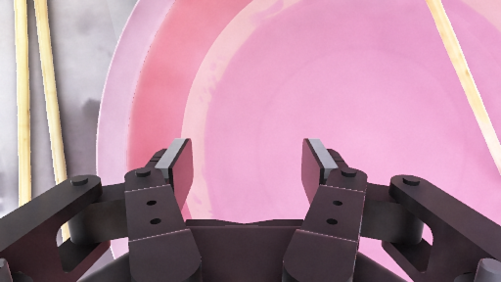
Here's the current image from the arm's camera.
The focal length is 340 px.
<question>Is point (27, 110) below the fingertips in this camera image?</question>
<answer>Nope.</answer>
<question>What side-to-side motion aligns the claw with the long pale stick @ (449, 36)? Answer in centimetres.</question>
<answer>Roughly 17.5 cm to the right.</answer>
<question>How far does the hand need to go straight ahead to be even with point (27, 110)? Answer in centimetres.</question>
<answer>26.6 cm forward.</answer>
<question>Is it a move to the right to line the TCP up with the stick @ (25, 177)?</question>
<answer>Nope.</answer>
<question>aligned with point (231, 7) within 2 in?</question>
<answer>Nope.</answer>
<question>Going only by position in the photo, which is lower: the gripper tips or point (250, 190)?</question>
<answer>Point (250, 190) is lower in the photo.</answer>
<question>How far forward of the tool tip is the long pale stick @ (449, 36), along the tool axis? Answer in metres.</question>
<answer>0.166 m ahead.</answer>
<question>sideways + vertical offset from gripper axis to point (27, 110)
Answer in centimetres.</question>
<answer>Go 27.5 cm to the left and 4.1 cm down.</answer>
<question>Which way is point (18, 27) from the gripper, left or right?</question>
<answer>I'm going with left.</answer>
